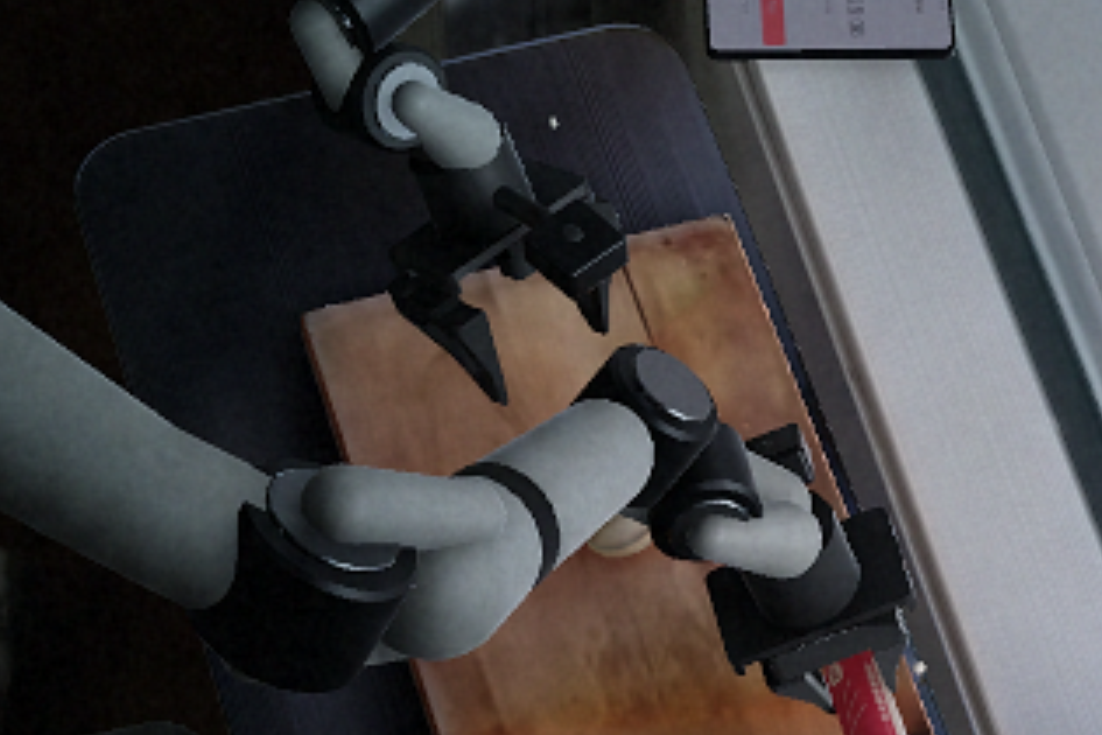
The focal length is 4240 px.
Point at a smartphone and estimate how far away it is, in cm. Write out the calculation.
Pixel: (806, 19)
Endpoints: (704, 12), (955, 12)
Apparent span = 955 − 704 = 251 px
Real span ≈ 15.6 cm
Distance from the camera = focal length × real span / apparent span = 4240 × 15.6 / 251 = 263.5 cm
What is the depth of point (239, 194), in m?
2.536
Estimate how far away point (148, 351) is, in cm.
247.3
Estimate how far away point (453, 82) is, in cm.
259.0
